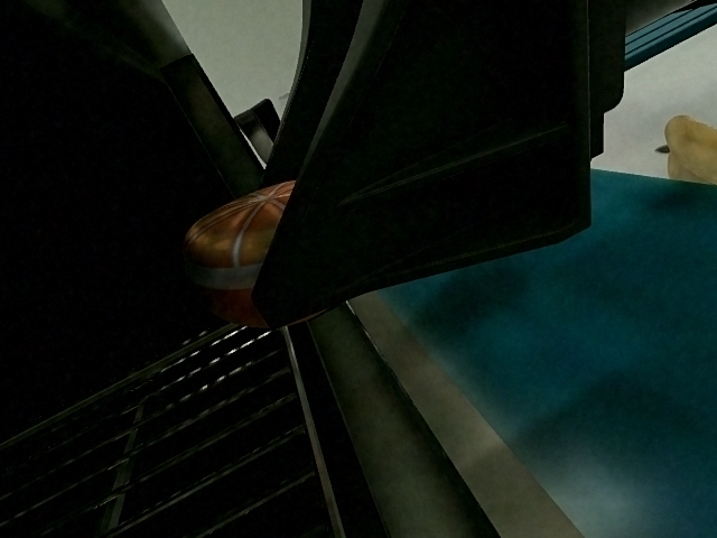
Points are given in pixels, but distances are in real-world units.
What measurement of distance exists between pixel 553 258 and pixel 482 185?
9.7 cm

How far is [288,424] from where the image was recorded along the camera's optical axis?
5.88 inches

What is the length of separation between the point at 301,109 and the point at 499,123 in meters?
0.07

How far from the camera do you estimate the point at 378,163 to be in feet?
0.25

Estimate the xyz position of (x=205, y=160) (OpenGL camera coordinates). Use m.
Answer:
(-0.074, 0.052, -0.157)

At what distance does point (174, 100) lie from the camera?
0.14 metres

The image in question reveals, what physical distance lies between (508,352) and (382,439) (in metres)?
0.06

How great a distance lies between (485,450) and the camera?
11.3 centimetres

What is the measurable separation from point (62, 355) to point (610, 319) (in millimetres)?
255

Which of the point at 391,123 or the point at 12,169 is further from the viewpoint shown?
the point at 12,169

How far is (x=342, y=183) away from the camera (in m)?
0.08

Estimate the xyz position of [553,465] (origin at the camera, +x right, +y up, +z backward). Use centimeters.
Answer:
(5.6, -5.7, -10.3)

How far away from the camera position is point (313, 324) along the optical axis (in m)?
0.22

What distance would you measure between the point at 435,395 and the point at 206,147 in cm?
15.5

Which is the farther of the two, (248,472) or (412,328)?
(412,328)

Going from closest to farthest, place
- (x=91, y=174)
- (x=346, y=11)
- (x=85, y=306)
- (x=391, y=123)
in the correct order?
(x=391, y=123), (x=346, y=11), (x=91, y=174), (x=85, y=306)

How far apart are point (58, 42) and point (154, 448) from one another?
179 millimetres

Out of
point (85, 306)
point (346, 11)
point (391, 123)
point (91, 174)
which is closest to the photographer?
point (391, 123)

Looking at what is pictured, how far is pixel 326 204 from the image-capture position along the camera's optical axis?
0.253 ft

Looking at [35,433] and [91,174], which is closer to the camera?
[91,174]

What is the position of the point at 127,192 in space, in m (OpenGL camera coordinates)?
(-0.110, 0.036, -0.150)

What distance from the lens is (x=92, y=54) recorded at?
0.224 ft

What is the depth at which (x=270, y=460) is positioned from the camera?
0.451 feet
